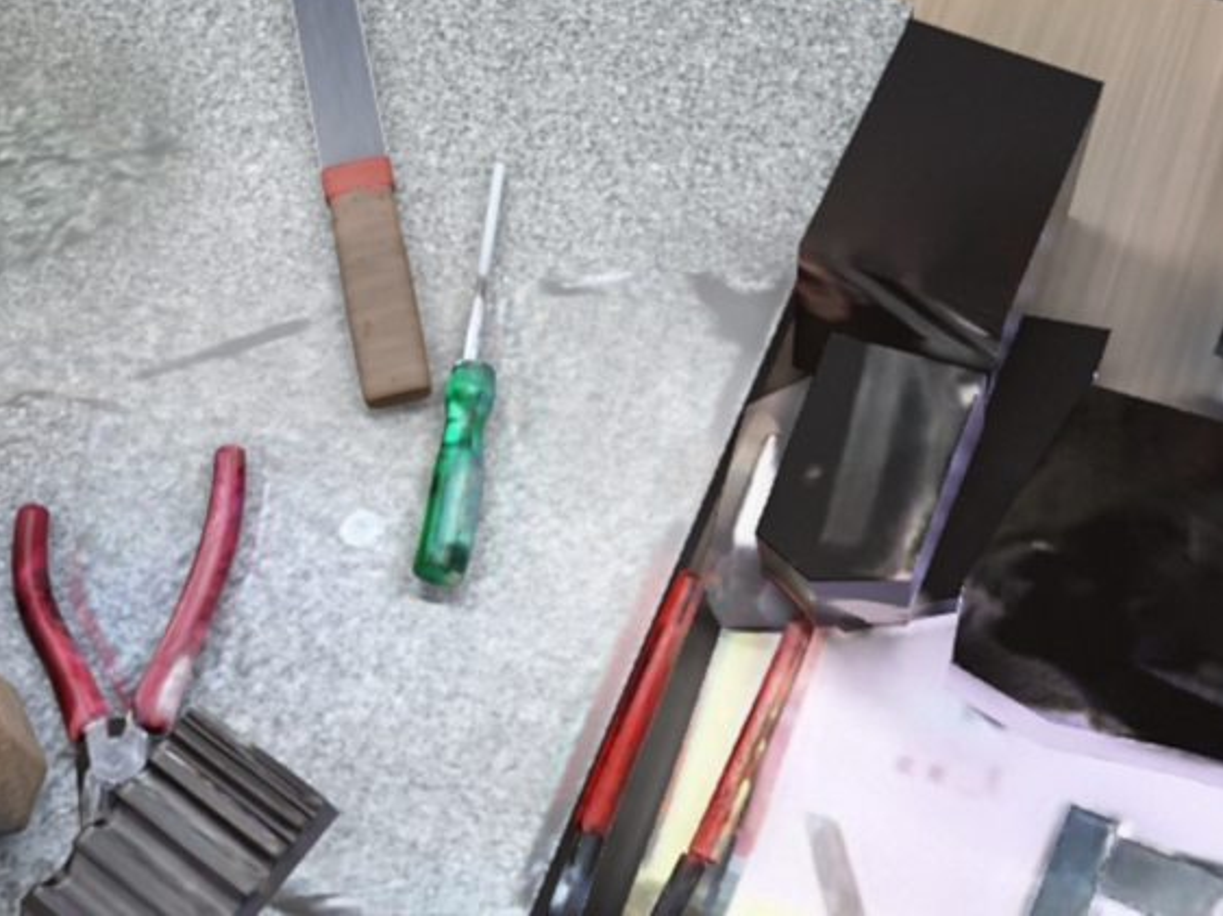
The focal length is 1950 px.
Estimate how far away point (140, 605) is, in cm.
75.7
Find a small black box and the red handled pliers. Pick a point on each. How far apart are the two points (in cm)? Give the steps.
Small black box: pixel (939, 434), depth ~ 73.0 cm
Red handled pliers: pixel (105, 766), depth ~ 71.6 cm
Gap across the image ~ 33.0 cm
Depth gap = 73.0 - 71.6 = 1.4 cm
Distance = sqrt(gap across the image**2 + depth gap**2) = sqrt(33.0**2 + 1.4**2) = 33.0 cm
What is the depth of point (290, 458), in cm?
78.7
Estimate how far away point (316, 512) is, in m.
0.776
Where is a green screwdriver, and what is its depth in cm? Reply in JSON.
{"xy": [455, 521], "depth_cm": 75.5}
